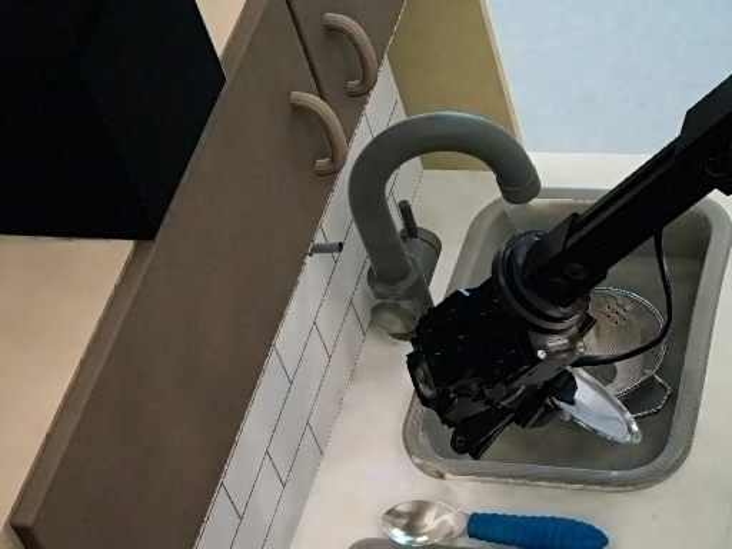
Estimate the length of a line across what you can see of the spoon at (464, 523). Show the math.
Real size ≈ 13.2 cm
Endpoints: (381, 522), (594, 527)
Size in pixels = sqrt((594 - 381)^2 + (527 - 522)^2) = 213 px
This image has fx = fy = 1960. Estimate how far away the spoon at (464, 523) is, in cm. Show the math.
Depth = focal length * real size / size in pixels = 1960 * 13.2 / 213 = 121.5 cm
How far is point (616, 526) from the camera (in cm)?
114.8
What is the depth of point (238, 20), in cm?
85.1
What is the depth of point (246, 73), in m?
0.837
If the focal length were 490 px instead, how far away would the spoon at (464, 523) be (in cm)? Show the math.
Depth = focal length * real size / size in pixels = 490 * 13.2 / 213 = 30.4 cm
